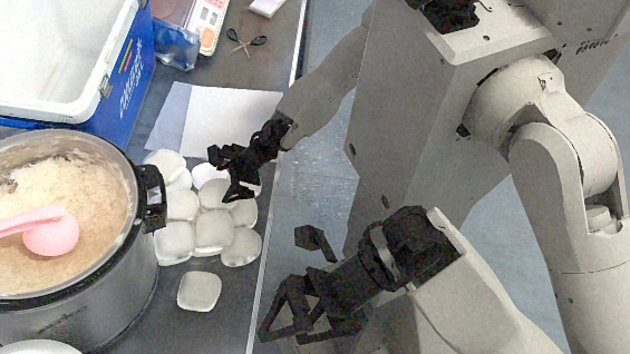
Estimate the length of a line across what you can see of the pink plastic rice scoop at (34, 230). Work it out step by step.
True size ≈ 8.6 cm
Edges: (34, 208), (34, 252)
Size in the image = 252 − 208 = 44 px
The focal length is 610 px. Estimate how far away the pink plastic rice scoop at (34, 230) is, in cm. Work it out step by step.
Distance = focal length × true size ÷ size in the image = 610 × 8.6 ÷ 44 = 119.2 cm
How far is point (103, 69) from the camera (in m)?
1.33
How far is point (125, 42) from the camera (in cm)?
143.5
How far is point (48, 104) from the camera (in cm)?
124.6
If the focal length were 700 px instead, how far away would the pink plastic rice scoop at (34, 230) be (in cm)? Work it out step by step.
Distance = focal length × true size ÷ size in the image = 700 × 8.6 ÷ 44 = 136.8 cm
